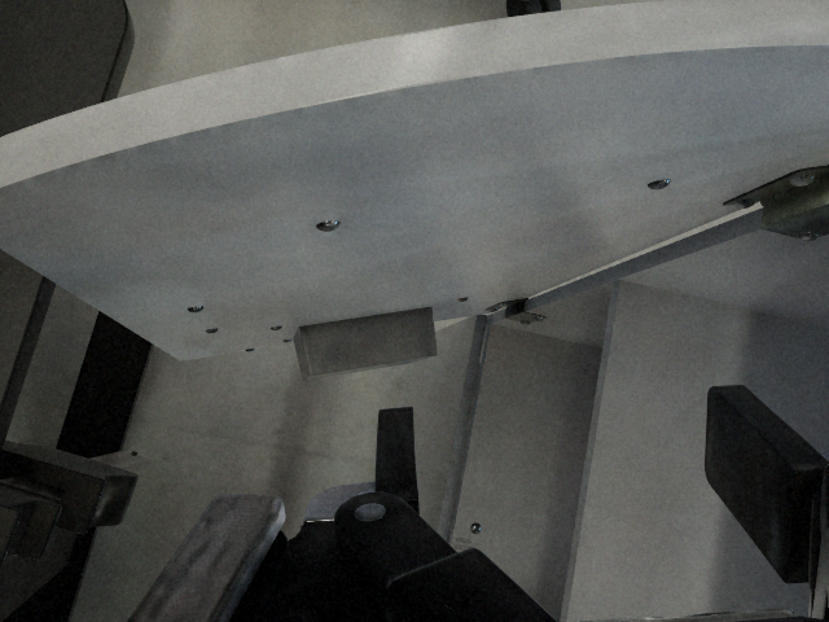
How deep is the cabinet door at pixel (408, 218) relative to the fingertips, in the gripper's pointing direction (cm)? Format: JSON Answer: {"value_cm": 6.9}
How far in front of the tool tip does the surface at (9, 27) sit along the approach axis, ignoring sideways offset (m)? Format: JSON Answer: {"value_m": 0.134}
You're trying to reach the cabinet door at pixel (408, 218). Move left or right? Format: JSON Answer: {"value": "left"}
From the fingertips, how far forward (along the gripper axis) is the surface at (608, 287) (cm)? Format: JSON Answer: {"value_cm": 27.1}
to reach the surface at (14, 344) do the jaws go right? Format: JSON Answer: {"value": false}
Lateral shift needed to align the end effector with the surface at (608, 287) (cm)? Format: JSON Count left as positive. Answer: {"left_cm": -8.5}
